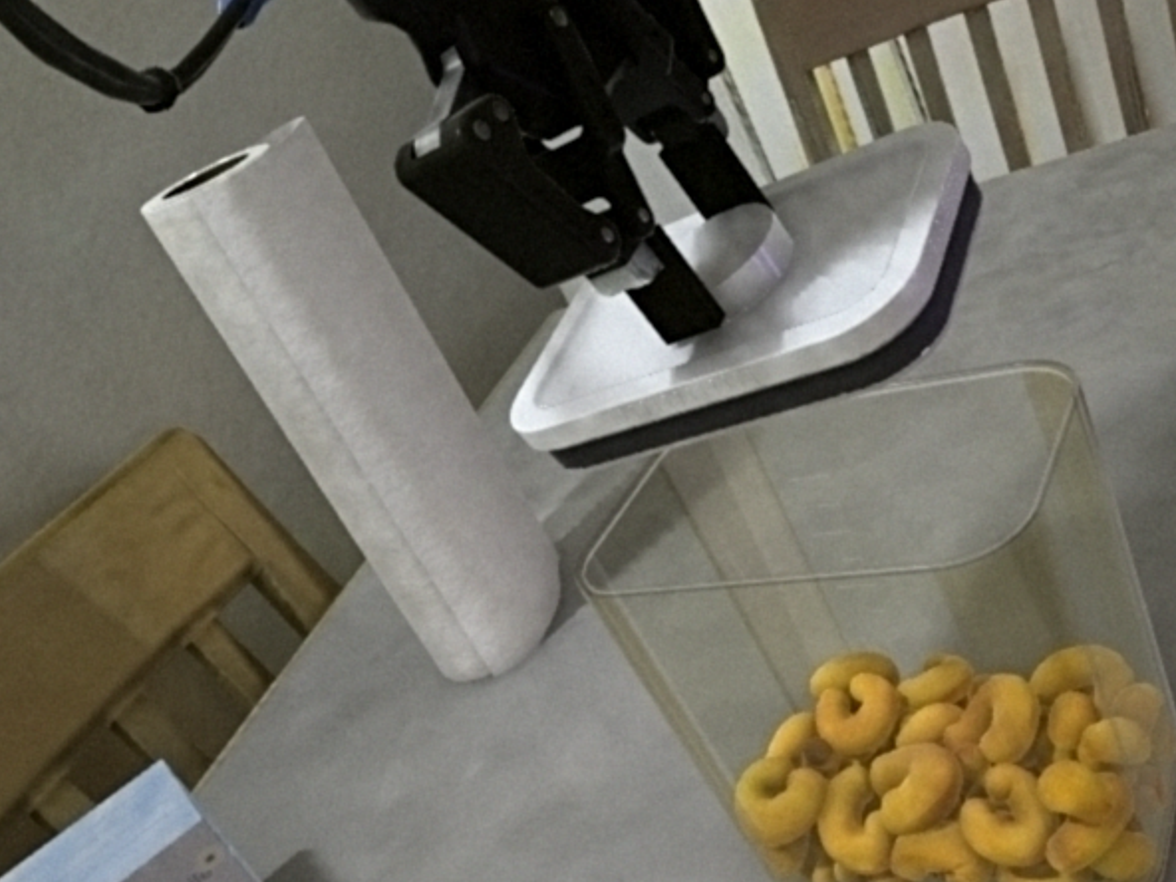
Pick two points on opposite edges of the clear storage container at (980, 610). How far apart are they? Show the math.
Physical span ≈ 15.5 cm
Edges: (681, 744), (1146, 609)
Apparent span = √((1146 − 681)² + (744 − 609)²) = 484 px
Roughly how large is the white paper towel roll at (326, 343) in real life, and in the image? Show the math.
Physical span ≈ 28.3 cm
Edges: (221, 161), (513, 665)
Apparent span = √((513 − 221)² + (665 − 161)²) = 582 px
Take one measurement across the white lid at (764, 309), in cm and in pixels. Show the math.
Physical span ≈ 16.5 cm
Edges: (510, 413), (980, 222)
Apparent span = √((980 − 510)² + (413 − 222)²) = 507 px
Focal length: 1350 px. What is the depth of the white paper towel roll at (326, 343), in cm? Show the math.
Depth = focal length × physical span ÷ apparent span = 1350 × 28.3 ÷ 582 = 65.6 cm
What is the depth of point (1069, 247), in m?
0.86
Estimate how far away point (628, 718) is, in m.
0.62
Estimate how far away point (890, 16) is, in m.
1.33
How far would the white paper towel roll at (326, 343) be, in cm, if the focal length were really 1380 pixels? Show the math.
Depth = focal length × physical span ÷ apparent span = 1380 × 28.3 ÷ 582 = 67.1 cm
